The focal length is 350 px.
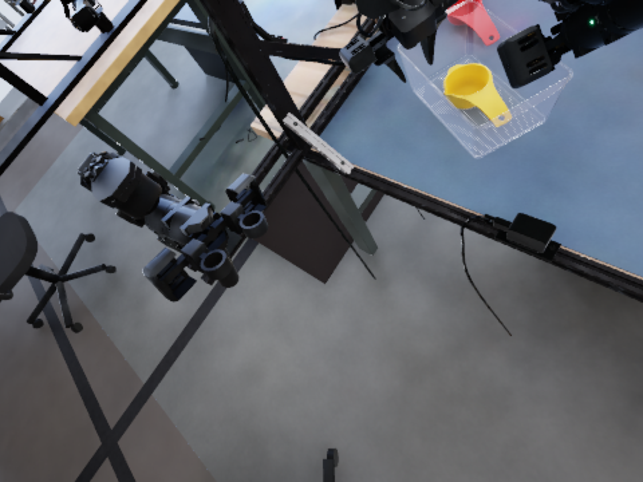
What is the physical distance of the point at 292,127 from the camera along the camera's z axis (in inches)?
24.85

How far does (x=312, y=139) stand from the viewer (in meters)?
0.646

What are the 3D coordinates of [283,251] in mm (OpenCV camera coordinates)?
(-187, 47, 1656)

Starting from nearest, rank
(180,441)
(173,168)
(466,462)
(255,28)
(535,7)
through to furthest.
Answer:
(255,28)
(535,7)
(466,462)
(180,441)
(173,168)

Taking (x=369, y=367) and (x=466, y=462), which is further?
(x=369, y=367)

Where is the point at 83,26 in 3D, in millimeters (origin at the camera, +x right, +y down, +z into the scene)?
(-728, -656, 1020)

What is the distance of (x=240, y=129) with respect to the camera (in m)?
2.112

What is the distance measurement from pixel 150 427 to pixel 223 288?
0.691 metres

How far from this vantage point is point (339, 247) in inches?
61.71

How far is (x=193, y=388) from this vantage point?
1536mm

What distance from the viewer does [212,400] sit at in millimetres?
1485

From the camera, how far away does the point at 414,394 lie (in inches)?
49.44

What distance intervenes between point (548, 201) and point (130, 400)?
6.040ft

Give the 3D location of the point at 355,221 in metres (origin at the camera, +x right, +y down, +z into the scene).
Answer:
(0.113, -0.068, 1.236)

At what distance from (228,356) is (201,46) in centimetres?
149.3

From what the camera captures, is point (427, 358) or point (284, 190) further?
point (284, 190)

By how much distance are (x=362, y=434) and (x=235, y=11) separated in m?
1.294

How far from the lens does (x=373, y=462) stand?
3.981ft

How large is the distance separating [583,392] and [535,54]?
1.097m

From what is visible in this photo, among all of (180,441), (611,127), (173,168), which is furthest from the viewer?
(173,168)

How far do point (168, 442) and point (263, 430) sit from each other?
0.464 metres

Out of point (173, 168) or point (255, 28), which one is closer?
point (255, 28)

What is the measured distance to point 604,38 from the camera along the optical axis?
398mm
